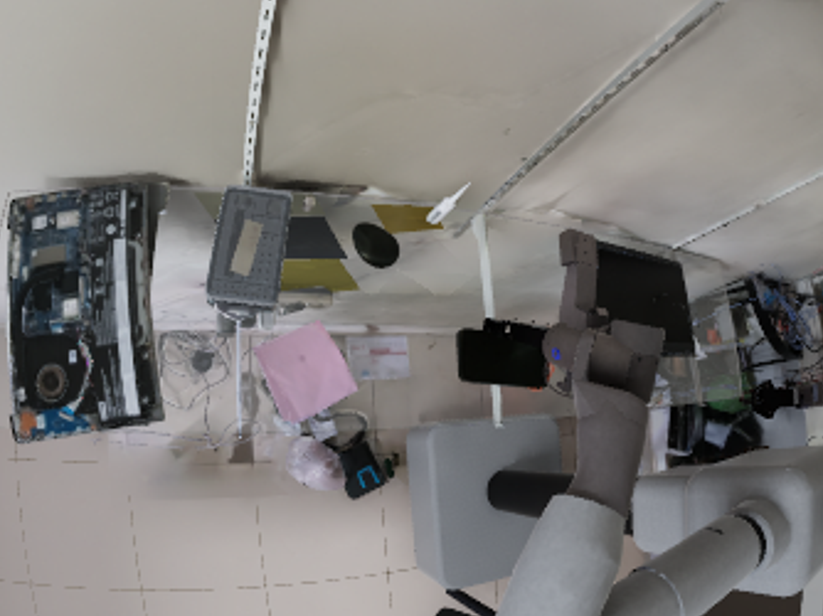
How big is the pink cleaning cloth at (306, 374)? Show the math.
Actual size: about 11.1 cm
Edge pixels: (287, 332), (322, 409)
Apparent size = sqrt((322 - 287)^2 + (409 - 332)^2) = 85 px
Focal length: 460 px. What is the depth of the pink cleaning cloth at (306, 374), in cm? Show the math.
Depth = focal length * actual size / apparent size = 460 * 11.1 / 85 = 60.1 cm
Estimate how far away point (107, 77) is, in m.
0.351
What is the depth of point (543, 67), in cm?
43.6
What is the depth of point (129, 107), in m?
0.406
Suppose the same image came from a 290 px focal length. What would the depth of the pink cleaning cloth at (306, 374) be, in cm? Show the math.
Depth = focal length * actual size / apparent size = 290 * 11.1 / 85 = 37.9 cm
